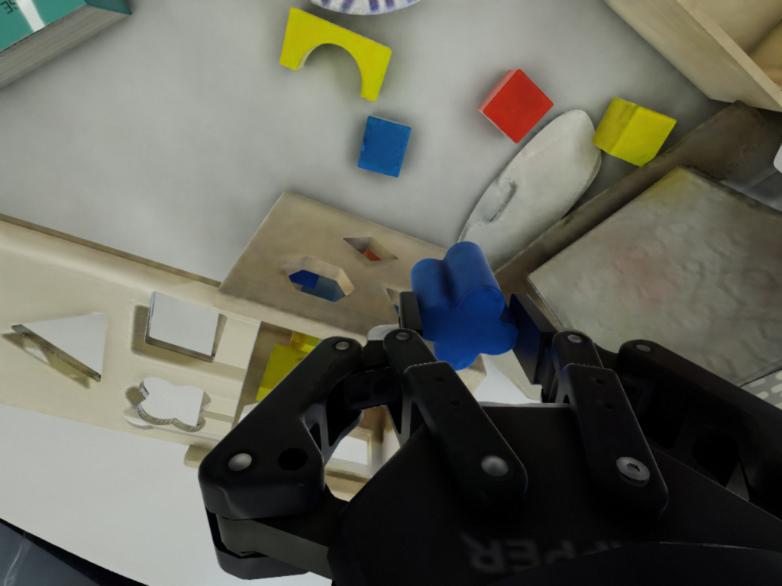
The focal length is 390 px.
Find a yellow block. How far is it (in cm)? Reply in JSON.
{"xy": [371, 68], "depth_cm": 22.3}
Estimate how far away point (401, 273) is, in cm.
25.5
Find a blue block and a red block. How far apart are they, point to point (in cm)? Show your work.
Blue block: pixel (472, 297), depth: about 14.7 cm
Red block: pixel (514, 91), depth: about 23.1 cm
Gap across the image: about 12.7 cm
Depth gap = 23.1 - 14.7 = 8.4 cm
Total distance = sqrt(gap across the image^2 + depth gap^2) = sqrt(12.7^2 + 8.4^2) = 15.2 cm
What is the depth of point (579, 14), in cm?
23.6
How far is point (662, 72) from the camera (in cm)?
25.3
